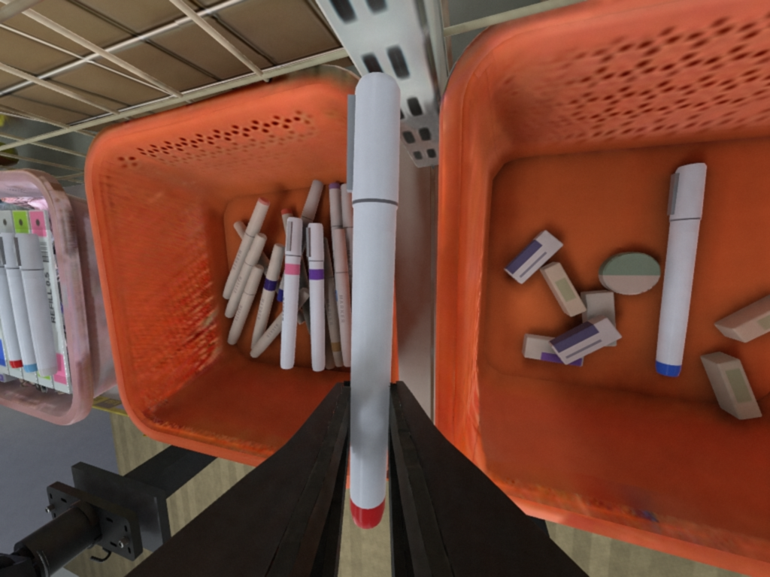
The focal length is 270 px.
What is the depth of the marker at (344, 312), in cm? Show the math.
Actual span ≈ 12.7 cm
Edges: (338, 229), (349, 366)
Apparent span = √((349 - 338)² + (366 - 229)²) = 137 px
Depth = focal length · actual span / apparent span = 270 · 12.7 / 137 = 25.0 cm
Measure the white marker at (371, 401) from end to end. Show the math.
Actual span ≈ 9.7 cm
Edges: (369, 528), (374, 230)
Apparent span = √((374 - 369)² + (528 - 230)²) = 298 px
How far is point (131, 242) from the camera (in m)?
0.232
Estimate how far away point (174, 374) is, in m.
0.262
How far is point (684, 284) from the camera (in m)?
0.174
